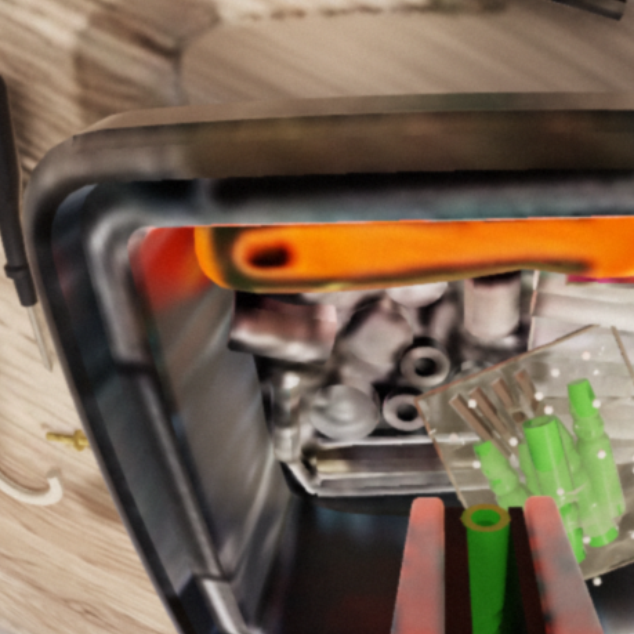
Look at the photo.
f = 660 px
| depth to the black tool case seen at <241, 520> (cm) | 12.5 |
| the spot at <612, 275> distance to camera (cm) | 9.6 |
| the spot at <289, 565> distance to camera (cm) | 14.4 |
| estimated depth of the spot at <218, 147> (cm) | 7.0 |
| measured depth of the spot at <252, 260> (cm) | 10.0 |
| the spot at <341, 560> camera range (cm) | 14.3 |
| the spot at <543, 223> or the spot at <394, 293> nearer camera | spot at <543, 223> |
